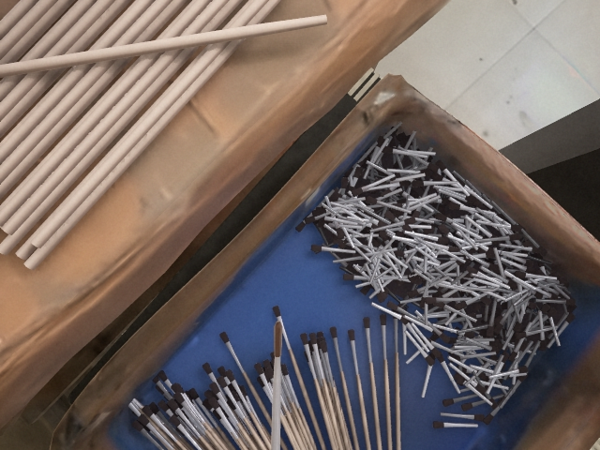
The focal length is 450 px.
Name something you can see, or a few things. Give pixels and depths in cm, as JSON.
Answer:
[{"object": "stick", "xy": [62, 45], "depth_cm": 15.7}, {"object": "paint brush", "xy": [223, 384], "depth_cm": 38.7}]

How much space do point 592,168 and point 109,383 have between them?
0.532 m

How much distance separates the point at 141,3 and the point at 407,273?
0.326 metres

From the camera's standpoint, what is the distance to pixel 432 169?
39.7 cm

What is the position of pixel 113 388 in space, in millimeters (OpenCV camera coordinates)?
(-141, 124, 339)

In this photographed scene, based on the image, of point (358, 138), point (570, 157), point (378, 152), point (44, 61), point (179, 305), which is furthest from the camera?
point (570, 157)

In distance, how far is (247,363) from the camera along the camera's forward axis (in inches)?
16.13

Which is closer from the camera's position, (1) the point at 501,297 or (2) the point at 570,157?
(1) the point at 501,297

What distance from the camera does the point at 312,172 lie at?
1.162 ft

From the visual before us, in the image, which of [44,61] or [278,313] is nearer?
[44,61]

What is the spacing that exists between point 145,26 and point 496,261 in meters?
0.344

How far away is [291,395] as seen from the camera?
40.6 centimetres

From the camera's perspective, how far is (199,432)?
38.4cm

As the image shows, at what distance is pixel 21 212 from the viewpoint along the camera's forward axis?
152 millimetres

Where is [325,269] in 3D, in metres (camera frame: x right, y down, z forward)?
(0.024, 0.042, 0.419)

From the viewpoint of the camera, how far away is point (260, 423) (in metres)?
0.400

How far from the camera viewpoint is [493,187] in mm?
391

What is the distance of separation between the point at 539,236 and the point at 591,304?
0.083 m
